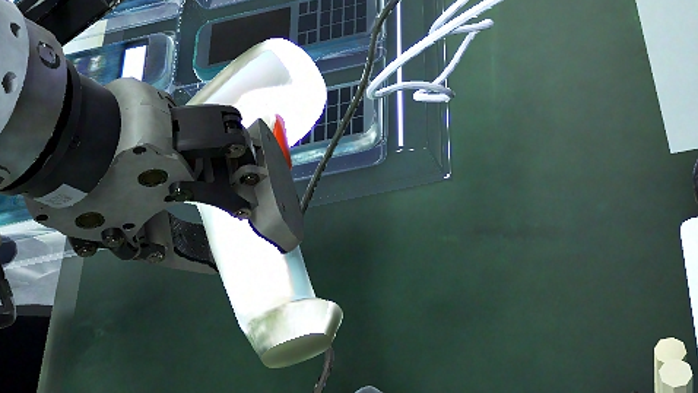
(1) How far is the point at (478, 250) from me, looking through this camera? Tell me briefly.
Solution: Looks like 934 mm.
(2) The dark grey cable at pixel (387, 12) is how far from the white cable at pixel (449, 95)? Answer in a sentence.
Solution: I get 62 mm.
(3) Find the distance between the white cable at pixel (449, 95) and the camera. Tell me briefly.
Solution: Depth: 838 mm.
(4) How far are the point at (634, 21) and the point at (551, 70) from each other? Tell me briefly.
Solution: Roughly 60 mm in a straight line.
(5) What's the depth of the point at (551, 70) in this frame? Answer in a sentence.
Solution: That's 1014 mm.
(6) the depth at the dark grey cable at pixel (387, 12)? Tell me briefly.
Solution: Looks like 869 mm.
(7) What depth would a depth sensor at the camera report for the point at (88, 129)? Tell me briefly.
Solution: Roughly 692 mm.
